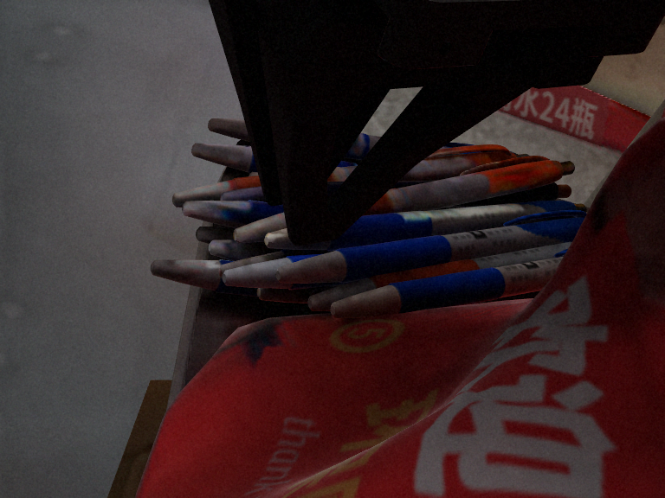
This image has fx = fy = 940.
what depth is the blue pen at 429,253 at
[cm] Number only.

29.0

what depth is the point at 58,497 at
[cm] Number only.

75.5

what depth is the point at 594,333 at
[cm] Number only.

18.6

what depth is the point at 567,334 at
[cm] Number only.

18.8

what depth is the point at 193,179 at
[cm] Number only.

101.1

what depth is the point at 434,414 at
[cm] Number only.

17.5

Are the camera and the point at 286,410 separated by more than 50 cm? (yes/no)

No

Estimate how far from the lens the point at 252,333 is. [cm] Number only.

26.4

